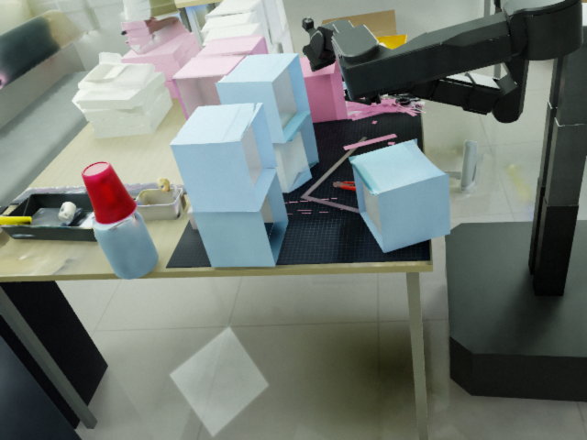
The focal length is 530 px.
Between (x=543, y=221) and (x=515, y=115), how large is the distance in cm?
32.4

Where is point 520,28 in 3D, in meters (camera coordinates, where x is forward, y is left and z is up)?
(1.014, -0.435, 0.367)

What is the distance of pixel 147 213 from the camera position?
136.8 cm

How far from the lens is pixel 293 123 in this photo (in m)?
1.33

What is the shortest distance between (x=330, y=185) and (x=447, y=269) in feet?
2.21

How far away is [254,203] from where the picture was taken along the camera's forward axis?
1.05m

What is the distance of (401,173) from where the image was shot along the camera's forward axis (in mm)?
1070

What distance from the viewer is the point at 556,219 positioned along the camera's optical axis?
4.804 feet

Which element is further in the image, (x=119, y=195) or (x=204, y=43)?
(x=204, y=43)

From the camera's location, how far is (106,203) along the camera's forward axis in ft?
3.66

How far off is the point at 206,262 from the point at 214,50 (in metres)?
0.58

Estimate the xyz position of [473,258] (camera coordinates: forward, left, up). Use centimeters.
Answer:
(182.7, -62.3, -13.5)

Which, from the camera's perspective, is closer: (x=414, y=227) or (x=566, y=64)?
(x=414, y=227)

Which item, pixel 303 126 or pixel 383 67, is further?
pixel 303 126

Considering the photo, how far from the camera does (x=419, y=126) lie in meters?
1.52

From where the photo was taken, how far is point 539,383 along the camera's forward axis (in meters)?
1.56

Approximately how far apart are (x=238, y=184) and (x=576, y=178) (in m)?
0.92
